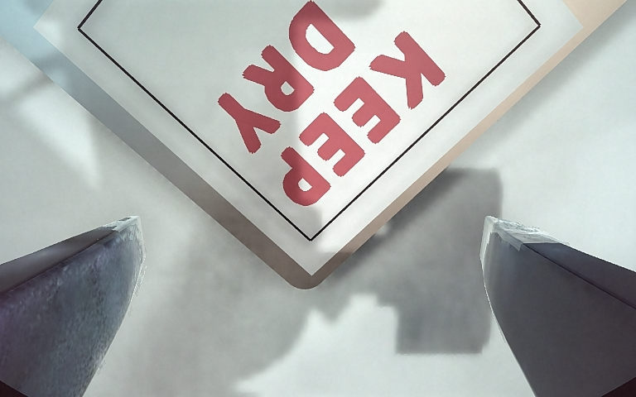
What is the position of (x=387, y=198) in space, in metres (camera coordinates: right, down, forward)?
(0.018, 0.000, 0.130)

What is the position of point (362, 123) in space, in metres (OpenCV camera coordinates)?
(0.011, -0.018, 0.123)

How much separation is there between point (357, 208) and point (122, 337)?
0.095 meters

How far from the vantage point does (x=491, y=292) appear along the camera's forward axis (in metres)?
0.118

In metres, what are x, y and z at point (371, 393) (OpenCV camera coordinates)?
(0.018, 0.067, 0.173)

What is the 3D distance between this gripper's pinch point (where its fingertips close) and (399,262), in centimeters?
4.1

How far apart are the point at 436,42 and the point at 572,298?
0.209ft

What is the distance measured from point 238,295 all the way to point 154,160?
57mm

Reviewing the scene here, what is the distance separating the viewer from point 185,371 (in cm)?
17.2

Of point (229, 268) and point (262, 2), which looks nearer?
point (262, 2)

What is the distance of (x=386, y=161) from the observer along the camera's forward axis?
0.415 feet

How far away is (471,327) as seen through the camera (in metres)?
0.165

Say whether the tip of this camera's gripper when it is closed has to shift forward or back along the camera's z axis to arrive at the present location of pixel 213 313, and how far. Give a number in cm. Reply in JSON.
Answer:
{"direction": "forward", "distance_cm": 3.5}

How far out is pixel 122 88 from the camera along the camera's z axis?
0.398 feet

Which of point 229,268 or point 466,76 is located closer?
point 466,76

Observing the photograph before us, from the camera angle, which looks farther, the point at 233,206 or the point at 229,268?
the point at 229,268

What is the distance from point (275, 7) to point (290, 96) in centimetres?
2.0

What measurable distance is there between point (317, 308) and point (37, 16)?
0.367 feet

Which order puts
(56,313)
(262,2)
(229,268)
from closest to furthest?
(56,313), (262,2), (229,268)

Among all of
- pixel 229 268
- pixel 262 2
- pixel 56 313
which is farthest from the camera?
pixel 229 268

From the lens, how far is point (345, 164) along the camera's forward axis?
127 mm

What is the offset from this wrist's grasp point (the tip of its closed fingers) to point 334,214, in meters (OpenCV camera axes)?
(0.006, -0.006, 0.001)

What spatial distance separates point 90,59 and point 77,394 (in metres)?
0.075

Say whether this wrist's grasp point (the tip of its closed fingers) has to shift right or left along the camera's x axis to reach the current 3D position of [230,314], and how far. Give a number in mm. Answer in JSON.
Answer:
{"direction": "left", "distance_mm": 27}

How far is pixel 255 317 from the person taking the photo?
165 millimetres

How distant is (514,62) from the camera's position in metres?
0.119

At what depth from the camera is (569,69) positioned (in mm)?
141
